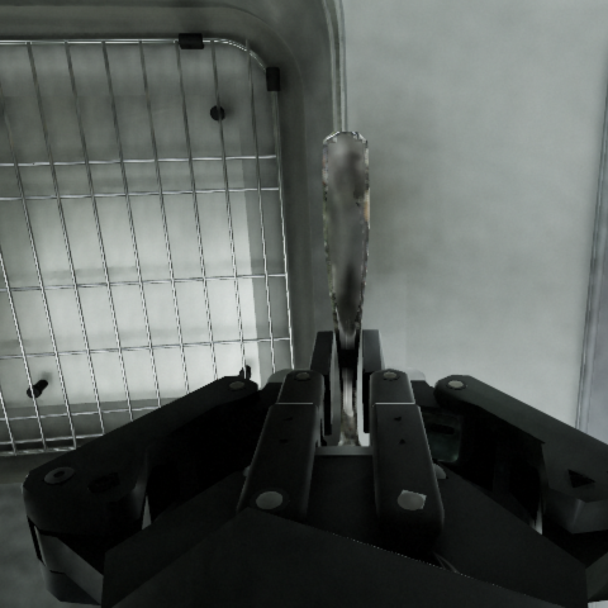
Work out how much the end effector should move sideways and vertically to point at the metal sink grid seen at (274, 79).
left 6.3 cm, up 12.1 cm

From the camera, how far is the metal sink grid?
approx. 40.7 cm

